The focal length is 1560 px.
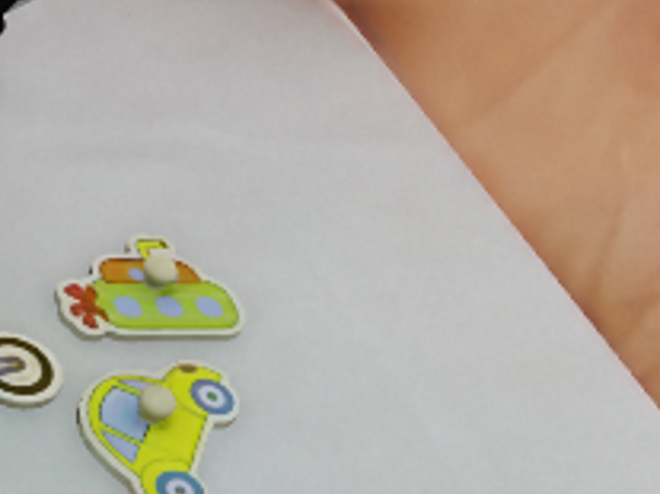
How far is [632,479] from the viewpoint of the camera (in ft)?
1.97

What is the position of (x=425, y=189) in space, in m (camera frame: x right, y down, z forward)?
(0.042, -0.025, 0.695)

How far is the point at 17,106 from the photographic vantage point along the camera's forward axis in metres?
0.61

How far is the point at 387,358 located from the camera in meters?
0.59

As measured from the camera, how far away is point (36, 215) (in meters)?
0.56

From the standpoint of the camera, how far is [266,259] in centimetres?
60.5

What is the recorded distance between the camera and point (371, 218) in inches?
25.95

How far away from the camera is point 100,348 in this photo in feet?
1.73

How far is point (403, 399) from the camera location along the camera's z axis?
1.891 ft

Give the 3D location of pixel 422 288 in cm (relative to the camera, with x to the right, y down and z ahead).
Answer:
(3.8, 1.7, 63.6)

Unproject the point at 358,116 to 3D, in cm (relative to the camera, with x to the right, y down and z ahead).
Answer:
(1.3, -6.0, 71.9)

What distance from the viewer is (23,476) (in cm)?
46.9
